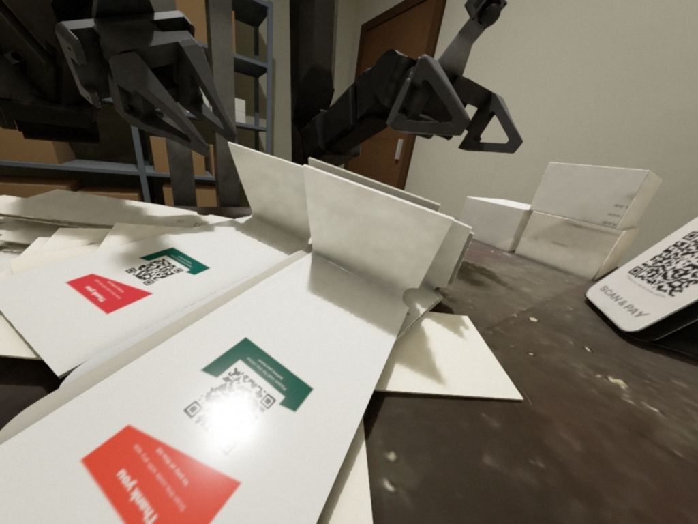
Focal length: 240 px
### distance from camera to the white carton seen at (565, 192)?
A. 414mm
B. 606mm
A

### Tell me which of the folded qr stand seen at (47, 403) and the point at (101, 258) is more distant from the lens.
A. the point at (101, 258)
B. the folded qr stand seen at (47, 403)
A

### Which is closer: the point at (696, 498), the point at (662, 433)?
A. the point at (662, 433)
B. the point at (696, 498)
B

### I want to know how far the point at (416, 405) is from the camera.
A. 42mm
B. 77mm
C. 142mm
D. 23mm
C

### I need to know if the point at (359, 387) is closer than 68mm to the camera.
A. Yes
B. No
B

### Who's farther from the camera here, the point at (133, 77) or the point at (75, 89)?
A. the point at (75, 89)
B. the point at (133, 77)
A

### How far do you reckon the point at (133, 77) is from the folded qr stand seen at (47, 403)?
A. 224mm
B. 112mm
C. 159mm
A

